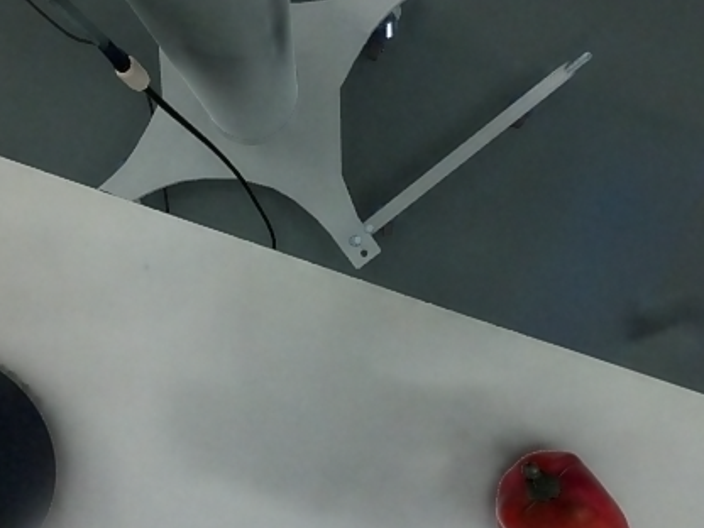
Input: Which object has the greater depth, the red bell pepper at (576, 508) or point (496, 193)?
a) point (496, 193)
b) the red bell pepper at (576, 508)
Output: a) point (496, 193)
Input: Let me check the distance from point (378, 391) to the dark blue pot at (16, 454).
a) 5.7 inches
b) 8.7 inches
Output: b) 8.7 inches
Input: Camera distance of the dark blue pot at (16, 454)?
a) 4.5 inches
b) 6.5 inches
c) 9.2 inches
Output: c) 9.2 inches
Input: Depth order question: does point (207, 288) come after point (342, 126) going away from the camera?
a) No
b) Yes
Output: a) No
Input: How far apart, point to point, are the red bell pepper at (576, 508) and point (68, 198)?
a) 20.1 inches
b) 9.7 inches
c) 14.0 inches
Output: c) 14.0 inches
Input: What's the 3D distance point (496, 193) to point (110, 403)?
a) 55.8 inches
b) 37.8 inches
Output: b) 37.8 inches
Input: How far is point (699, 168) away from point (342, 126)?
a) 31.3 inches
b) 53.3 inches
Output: a) 31.3 inches
